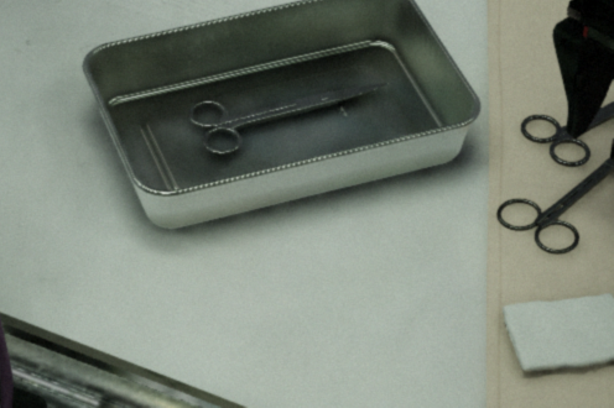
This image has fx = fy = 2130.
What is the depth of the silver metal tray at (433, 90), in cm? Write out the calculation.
Real size ≈ 23.5 cm
Edges: (113, 142), (452, 60)
Size in pixels = sqrt((452 - 113)^2 + (142 - 60)^2) = 349 px
Distance = focal length * real size / size in pixels = 2130 * 23.5 / 349 = 143.4 cm
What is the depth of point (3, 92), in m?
1.472
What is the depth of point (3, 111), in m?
1.456
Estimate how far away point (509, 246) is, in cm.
135.1
